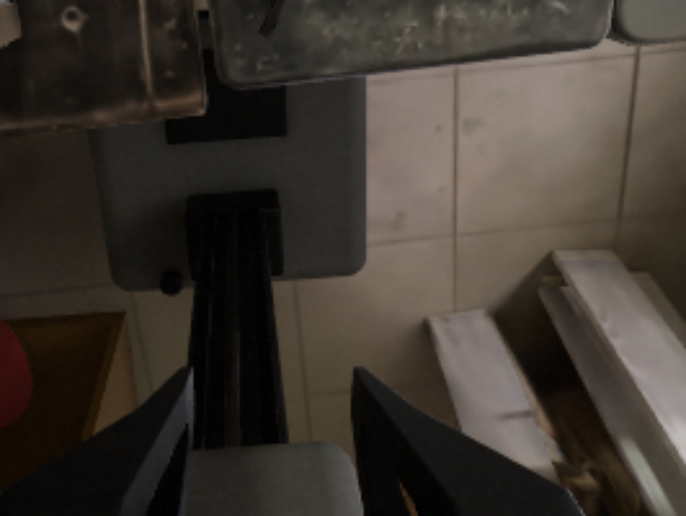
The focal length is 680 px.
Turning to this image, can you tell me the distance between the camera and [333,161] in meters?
1.144

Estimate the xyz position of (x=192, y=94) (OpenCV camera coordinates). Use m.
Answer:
(-0.092, -0.098, 0.392)

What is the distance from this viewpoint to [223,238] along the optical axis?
1004 millimetres

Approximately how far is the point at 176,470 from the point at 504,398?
1.342 metres

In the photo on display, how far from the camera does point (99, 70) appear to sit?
0.377 m

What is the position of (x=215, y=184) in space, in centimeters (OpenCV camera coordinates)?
(-22.3, -12.7, 112.9)

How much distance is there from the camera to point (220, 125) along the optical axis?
42.43 inches

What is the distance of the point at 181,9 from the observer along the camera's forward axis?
37.0 cm

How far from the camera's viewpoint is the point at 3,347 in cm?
132.2

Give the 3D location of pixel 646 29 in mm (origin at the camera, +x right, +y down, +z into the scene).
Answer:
(175, -136, 422)

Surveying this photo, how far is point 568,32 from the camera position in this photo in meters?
0.416

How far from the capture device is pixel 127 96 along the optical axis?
38.6 centimetres

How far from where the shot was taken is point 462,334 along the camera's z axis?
1.536m
